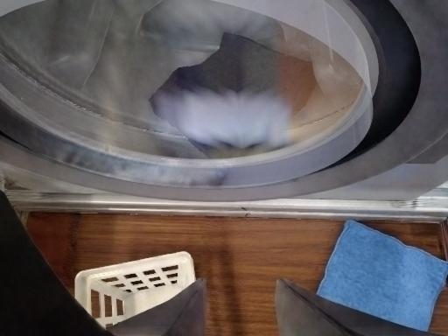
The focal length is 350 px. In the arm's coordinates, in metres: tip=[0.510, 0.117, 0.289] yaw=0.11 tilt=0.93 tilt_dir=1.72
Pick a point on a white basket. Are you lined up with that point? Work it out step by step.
White basket: pixel (185, 274)
Where the gripper would land if lowered straight down: (241, 294)
Offset right in the picture ≈ -0.049 m
Offset up in the picture ≈ 0.017 m
Picture right, in the arm's axes = (cos(yaw), sin(yaw)) = (cos(0.11), sin(0.11)) = (0.994, 0.110)
Picture up, in the arm's axes = (-sin(yaw), cos(yaw)) = (-0.110, 0.994)
Move = offset right · picture right + offset up · picture up = -0.049 · (0.994, 0.110) + 0.017 · (-0.110, 0.994) = (-0.051, 0.012) m
New position = tip + move = (0.510, 0.117) + (-0.051, 0.012) = (0.459, 0.129) m
Distance to move = √((-0.051)² + 0.012²) = 0.052 m
Lined up (within 0.02 m)? 0.052 ≥ 0.02, so no
